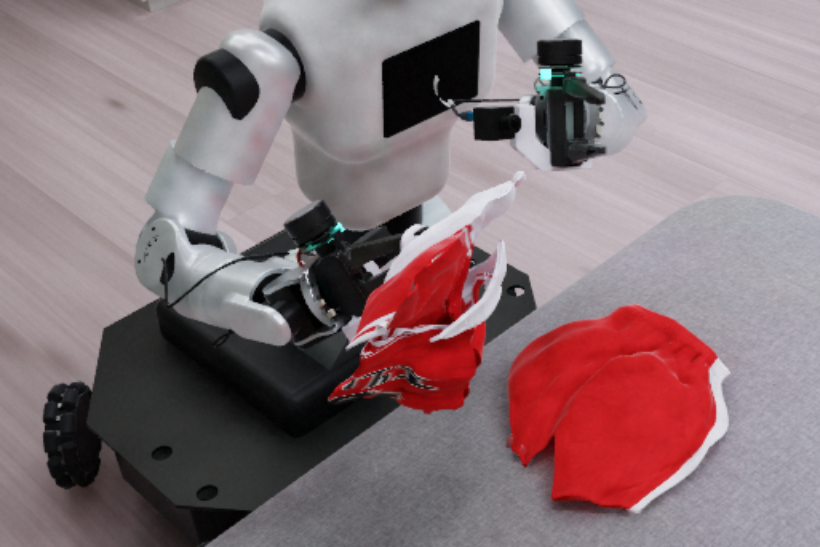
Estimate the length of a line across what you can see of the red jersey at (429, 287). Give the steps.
Real span ≈ 9.8 cm
Edges: (387, 273), (493, 310)
Span in the image = sqrt((493 - 387)^2 + (310 - 273)^2) = 112 px
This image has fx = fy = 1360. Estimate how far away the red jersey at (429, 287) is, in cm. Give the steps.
Depth = focal length * real span / span in the image = 1360 * 9.8 / 112 = 119.0 cm
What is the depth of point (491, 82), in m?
1.520
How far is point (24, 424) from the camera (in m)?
2.121
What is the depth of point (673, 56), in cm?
295.5
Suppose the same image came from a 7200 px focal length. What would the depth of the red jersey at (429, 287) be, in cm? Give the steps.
Depth = focal length * real span / span in the image = 7200 * 9.8 / 112 = 630.0 cm
